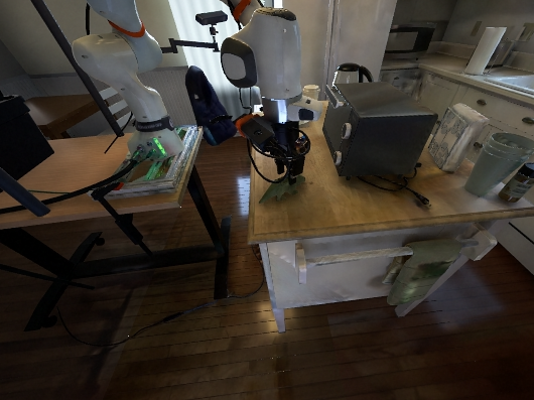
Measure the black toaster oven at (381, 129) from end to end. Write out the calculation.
Physical size ≈ 38.7 cm
Edges: (322, 131), (432, 129)
Size in the image = sqrt((432 - 322)^2 + (131 - 129)^2) = 110 px
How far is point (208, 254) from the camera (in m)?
1.367
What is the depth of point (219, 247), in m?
1.318
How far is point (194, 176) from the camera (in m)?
0.958
